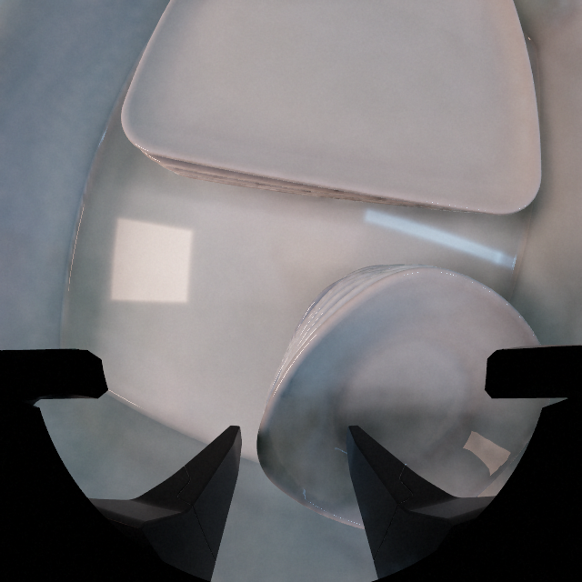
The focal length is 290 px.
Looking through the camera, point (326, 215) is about 0.18 m away.
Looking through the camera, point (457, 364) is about 0.12 m away.
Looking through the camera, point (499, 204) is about 0.11 m away.
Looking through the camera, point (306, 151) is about 0.13 m away.
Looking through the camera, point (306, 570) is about 0.11 m away.
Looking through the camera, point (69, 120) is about 0.14 m away.
